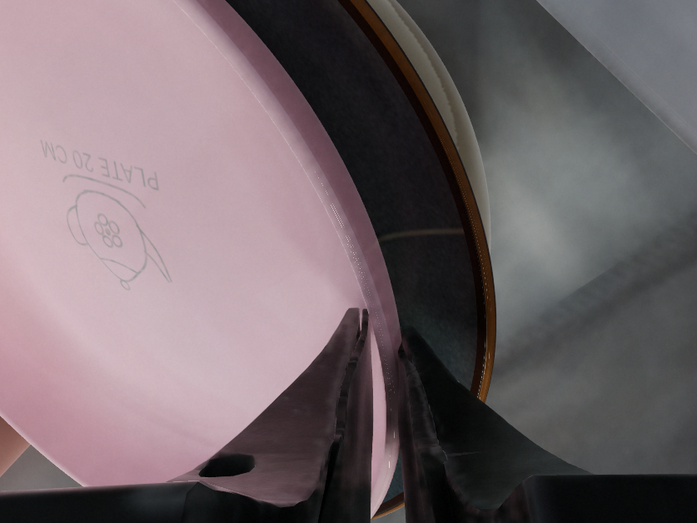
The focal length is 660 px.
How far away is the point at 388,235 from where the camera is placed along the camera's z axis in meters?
0.156

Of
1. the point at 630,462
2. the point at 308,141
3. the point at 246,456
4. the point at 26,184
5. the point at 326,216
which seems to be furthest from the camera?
the point at 26,184

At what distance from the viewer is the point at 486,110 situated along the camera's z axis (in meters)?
0.228

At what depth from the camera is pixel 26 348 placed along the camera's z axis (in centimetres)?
24.8

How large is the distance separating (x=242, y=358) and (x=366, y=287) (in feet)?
0.285

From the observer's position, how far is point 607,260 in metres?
0.237

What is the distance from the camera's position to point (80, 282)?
21.6cm

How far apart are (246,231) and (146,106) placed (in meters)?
0.038

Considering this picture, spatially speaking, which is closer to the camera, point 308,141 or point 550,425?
point 308,141

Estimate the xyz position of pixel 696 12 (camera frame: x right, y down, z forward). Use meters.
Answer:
(0.043, -0.030, 0.079)

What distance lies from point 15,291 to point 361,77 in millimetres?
174

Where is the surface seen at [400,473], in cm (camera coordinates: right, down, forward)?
(1.5, 6.0, 18.5)

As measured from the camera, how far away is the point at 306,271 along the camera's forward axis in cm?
16.1

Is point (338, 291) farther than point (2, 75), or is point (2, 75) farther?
point (2, 75)

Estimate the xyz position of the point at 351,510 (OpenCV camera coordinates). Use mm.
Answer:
(1, 42, 110)

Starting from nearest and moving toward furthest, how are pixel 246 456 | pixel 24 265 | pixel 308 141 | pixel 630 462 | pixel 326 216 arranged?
pixel 246 456 < pixel 308 141 < pixel 326 216 < pixel 630 462 < pixel 24 265

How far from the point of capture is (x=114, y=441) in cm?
24.3

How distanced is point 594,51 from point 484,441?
5.4cm

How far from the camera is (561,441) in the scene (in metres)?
0.207

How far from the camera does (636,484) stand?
0.031m

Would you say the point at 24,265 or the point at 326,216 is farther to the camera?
the point at 24,265

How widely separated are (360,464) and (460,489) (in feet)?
0.206

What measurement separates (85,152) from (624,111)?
16.3 centimetres
